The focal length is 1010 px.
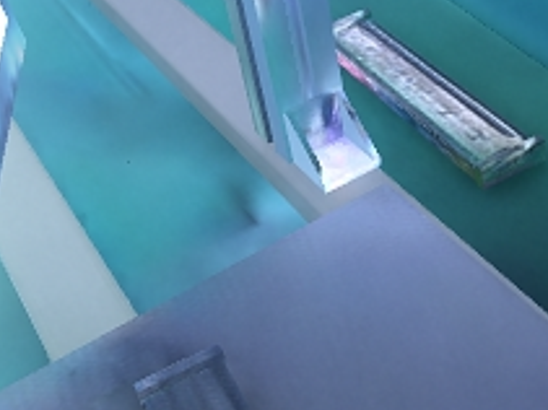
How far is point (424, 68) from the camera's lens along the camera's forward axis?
60.8cm

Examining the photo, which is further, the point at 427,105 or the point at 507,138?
the point at 427,105

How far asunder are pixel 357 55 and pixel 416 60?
39 millimetres

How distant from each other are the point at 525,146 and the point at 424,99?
0.244ft

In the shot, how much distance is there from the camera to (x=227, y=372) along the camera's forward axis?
43.1 centimetres

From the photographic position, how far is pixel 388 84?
0.60 m

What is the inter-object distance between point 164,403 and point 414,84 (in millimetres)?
267

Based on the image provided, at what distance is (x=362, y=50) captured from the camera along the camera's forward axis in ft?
2.09

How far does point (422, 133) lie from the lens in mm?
579

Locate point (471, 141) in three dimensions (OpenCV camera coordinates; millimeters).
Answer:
(106, -34, 548)

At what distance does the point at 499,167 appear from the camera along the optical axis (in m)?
0.53

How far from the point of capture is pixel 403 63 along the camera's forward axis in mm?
616

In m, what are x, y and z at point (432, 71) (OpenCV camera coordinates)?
(0.095, -0.081, 0.609)

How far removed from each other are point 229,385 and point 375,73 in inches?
10.09

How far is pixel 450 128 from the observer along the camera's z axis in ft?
1.84
